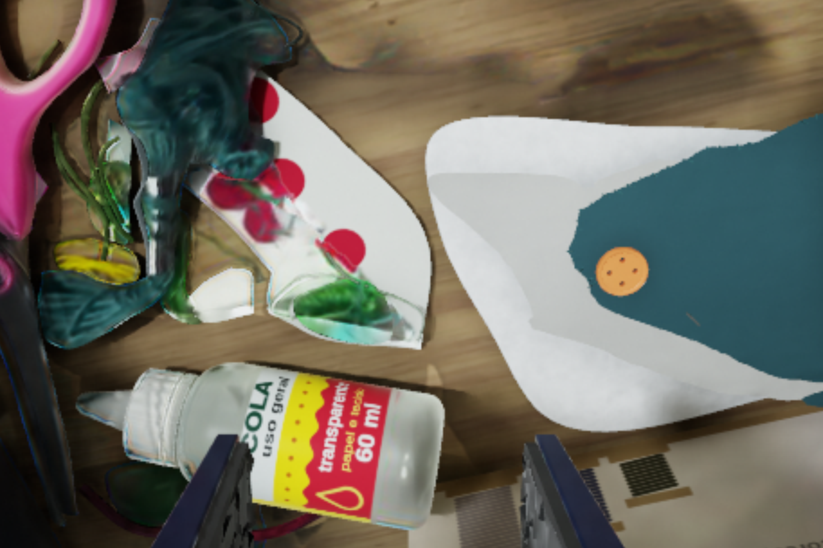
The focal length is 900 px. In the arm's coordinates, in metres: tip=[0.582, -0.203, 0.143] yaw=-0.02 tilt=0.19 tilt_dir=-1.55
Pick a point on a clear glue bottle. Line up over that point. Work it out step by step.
Clear glue bottle: pixel (305, 455)
Going straight down, the gripper lands at: (382, 277)
Gap right in the image ~ -0.020 m
Gap up in the image ~ -0.035 m
Image right, in the arm's axes = (cos(yaw), sin(yaw)) = (cos(-0.02), sin(-0.02)) = (1.000, -0.020)
Image up, in the arm's axes = (-sin(yaw), cos(yaw)) = (0.020, 1.000)
Move = gap right * image right + gap up * image up = -0.020 * (1.000, -0.020) + (-0.035) * (0.020, 1.000) = (-0.021, -0.035) m
Goal = tip + move = (0.582, -0.203) + (-0.021, -0.035) = (0.561, -0.238) m
Length of the move = sqrt((-0.021)**2 + (-0.035)**2) = 0.041 m
Lined up before moving (within 0.02 m)? 0.041 >= 0.02, so no
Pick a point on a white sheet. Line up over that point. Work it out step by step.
White sheet: pixel (681, 321)
Going straight down, the gripper lands at: (382, 277)
Gap right in the image ~ 0.082 m
Gap up in the image ~ -0.008 m
Image right, in the arm's axes = (cos(yaw), sin(yaw)) = (cos(-0.02), sin(-0.02)) = (1.000, -0.020)
Image up, in the arm's axes = (-sin(yaw), cos(yaw)) = (0.020, 1.000)
Move = gap right * image right + gap up * image up = 0.082 * (1.000, -0.020) + (-0.008) * (0.020, 1.000) = (0.082, -0.010) m
Goal = tip + move = (0.582, -0.203) + (0.082, -0.010) = (0.664, -0.213) m
Length of the move = sqrt(0.082**2 + (-0.010)**2) = 0.083 m
Lined up before moving (within 0.02 m)? 0.083 >= 0.02, so no
